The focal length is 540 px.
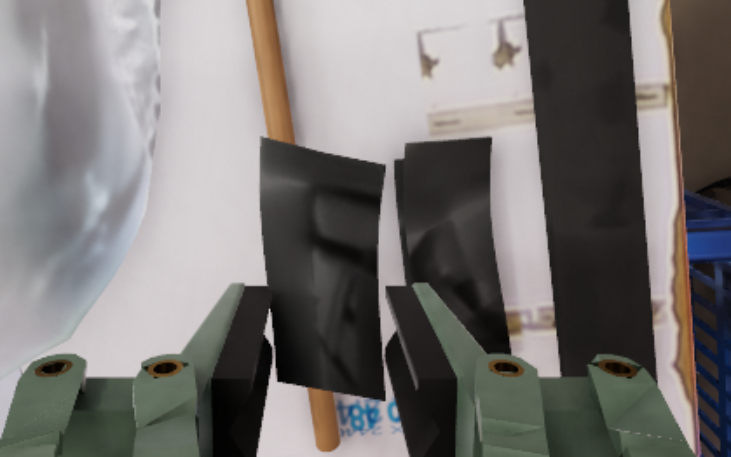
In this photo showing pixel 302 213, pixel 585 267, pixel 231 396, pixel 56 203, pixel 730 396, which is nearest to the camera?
pixel 231 396

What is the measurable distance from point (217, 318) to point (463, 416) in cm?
5.8

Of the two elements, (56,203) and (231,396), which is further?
(56,203)

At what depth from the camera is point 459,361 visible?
11.3cm

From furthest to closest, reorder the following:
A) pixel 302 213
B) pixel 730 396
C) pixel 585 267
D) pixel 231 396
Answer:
pixel 730 396
pixel 585 267
pixel 302 213
pixel 231 396

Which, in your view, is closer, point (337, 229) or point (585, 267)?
point (337, 229)

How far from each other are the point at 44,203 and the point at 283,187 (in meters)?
0.105

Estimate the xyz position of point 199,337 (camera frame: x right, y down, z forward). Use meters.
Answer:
(-0.036, 0.023, 0.119)

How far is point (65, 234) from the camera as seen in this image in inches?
7.89

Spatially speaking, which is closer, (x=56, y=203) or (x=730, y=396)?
(x=56, y=203)

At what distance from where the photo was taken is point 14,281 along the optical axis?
18.7cm

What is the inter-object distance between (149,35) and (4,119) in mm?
60

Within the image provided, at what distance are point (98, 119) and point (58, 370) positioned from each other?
0.137 m

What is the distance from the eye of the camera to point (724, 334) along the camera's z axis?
656 mm

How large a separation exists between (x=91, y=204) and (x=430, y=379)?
0.161 m

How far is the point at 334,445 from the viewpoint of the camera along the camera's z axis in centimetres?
24.4

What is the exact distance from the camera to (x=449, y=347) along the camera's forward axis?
0.119m

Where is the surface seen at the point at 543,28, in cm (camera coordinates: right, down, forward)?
(6.6, -7.6, 20.2)

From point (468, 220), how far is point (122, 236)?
139 millimetres

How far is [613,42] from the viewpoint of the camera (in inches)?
8.00

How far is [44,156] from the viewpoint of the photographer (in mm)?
194

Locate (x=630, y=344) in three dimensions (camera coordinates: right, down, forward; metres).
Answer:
(0.104, 0.044, 0.236)

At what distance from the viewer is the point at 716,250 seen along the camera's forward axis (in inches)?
20.13
